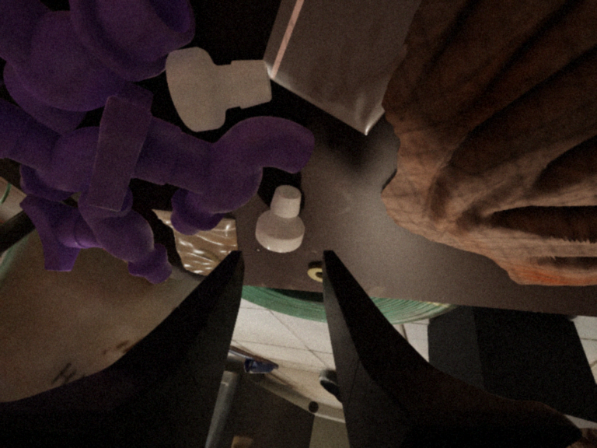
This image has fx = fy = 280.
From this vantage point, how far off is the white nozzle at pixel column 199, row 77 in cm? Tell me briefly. It's about 8.1cm away.
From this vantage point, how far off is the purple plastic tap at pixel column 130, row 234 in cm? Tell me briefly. It's about 15.8cm away.
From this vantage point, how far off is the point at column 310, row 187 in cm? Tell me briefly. It's about 13.3cm away.
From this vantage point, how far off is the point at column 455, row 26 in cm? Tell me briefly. It's about 7.2cm away.
